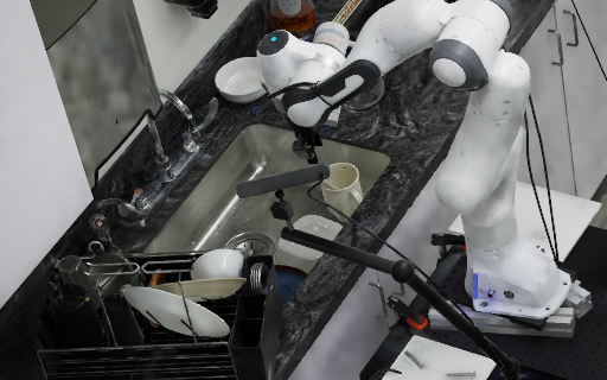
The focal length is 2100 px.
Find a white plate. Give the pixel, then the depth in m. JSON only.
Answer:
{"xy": [158, 306], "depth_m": 4.087}

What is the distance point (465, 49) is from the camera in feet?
12.80

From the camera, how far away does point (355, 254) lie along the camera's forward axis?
3.80 metres

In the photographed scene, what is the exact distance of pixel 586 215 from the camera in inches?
181.96

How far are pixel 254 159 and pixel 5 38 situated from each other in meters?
1.32

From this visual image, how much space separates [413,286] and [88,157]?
81.8 centimetres

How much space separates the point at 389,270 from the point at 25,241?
26.96 inches

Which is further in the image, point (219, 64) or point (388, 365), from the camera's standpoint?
point (219, 64)

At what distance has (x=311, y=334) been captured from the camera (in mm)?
4346

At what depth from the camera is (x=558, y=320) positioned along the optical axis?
4.33 metres

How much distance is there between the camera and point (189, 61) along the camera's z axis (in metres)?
4.88

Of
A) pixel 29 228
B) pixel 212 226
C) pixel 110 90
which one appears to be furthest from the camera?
pixel 212 226

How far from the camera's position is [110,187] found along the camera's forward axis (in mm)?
4670

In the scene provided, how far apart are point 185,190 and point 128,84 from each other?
0.49m

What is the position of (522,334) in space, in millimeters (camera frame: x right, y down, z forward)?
(455, 300, 4372)

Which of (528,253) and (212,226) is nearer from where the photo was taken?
(528,253)

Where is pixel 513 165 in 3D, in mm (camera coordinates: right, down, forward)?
(423, -49, 4223)

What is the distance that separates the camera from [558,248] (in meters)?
4.56
